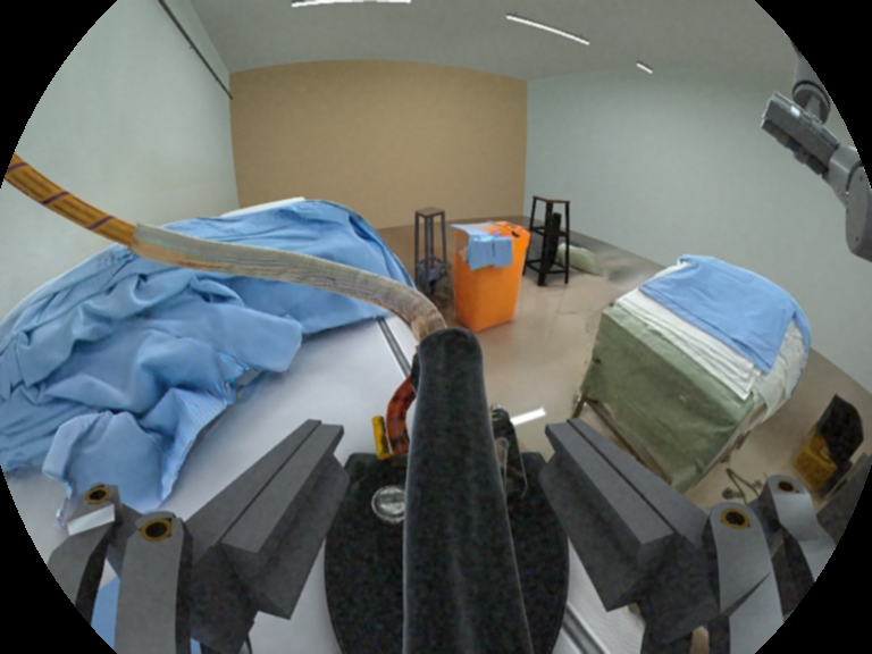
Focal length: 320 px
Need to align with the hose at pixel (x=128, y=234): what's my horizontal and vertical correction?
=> 184 mm to the left, then 92 mm up.
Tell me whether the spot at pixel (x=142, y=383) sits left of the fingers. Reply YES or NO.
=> YES.
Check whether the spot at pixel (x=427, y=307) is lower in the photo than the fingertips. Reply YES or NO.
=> NO.
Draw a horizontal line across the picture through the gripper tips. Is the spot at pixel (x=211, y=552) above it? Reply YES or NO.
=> NO.
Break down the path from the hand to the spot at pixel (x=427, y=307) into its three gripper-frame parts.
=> 8 mm to the left, then 41 mm up, then 104 mm forward.
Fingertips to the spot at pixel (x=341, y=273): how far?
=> 150 mm.
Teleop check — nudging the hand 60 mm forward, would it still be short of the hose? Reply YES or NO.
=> NO.
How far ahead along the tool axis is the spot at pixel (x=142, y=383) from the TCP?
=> 84 mm.
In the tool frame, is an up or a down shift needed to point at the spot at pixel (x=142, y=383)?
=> Down.
